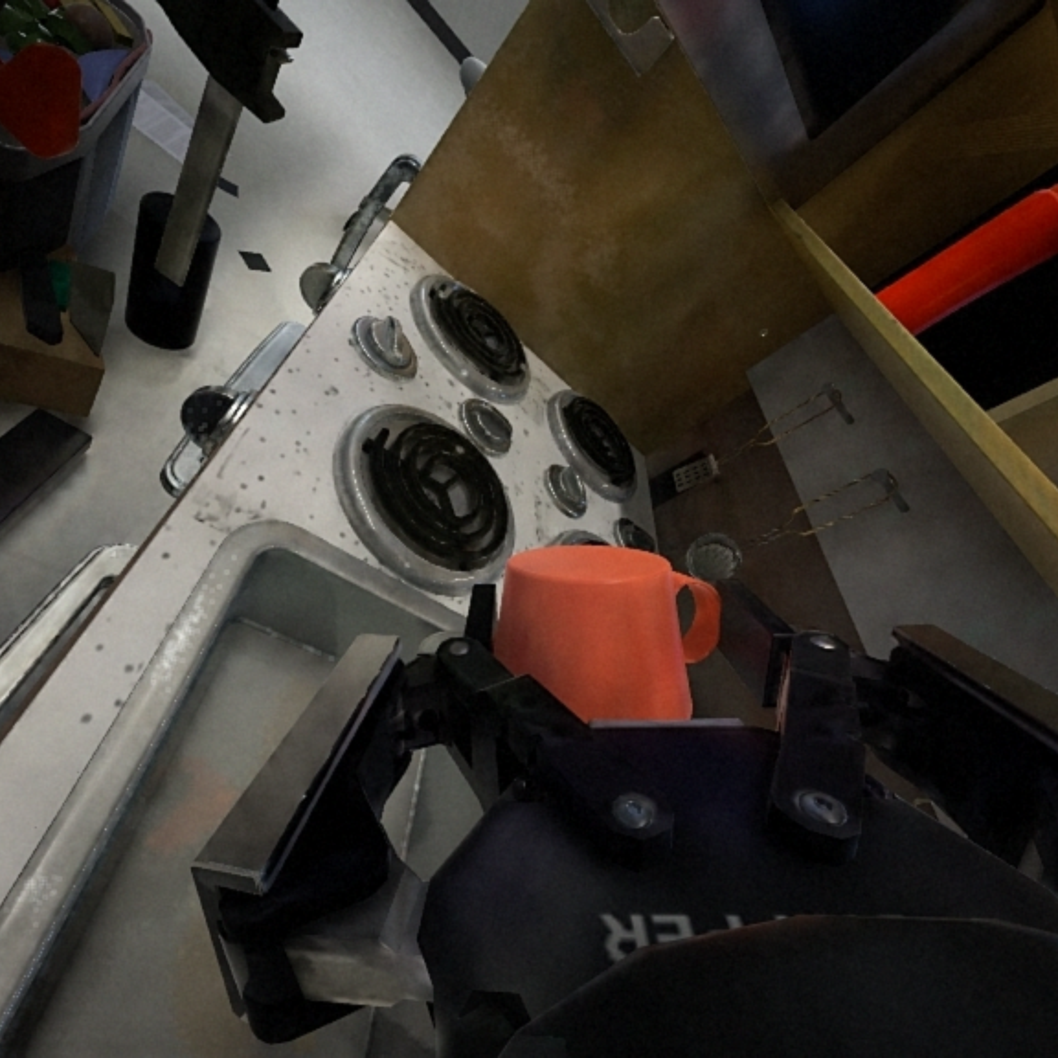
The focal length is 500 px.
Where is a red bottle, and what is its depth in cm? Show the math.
Location: (1053, 210)
Edge pixels: (988, 222), (1019, 274)
Span in pixels = √((1019 − 988)² + (274 − 222)²) = 61 px
Actual span ≈ 3.4 cm
Distance = focal length × actual span ÷ span in pixels = 500 × 3.4 ÷ 61 = 27.9 cm
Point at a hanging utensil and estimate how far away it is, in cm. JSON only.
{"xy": [719, 555], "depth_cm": 39.7}
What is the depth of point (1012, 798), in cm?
8.4
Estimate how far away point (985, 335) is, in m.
0.36
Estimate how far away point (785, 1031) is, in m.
0.03
